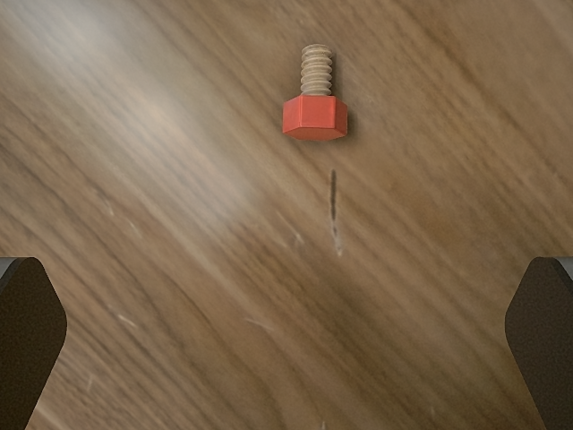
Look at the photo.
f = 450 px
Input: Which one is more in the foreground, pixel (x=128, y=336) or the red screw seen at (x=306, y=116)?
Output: Closer: the red screw seen at (x=306, y=116)
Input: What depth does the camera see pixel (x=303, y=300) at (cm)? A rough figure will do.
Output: The depth is 20 cm.
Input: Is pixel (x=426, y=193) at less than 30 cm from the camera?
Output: Yep
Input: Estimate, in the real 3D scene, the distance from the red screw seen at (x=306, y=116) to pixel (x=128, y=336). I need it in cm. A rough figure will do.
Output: Around 13 cm, point to point.
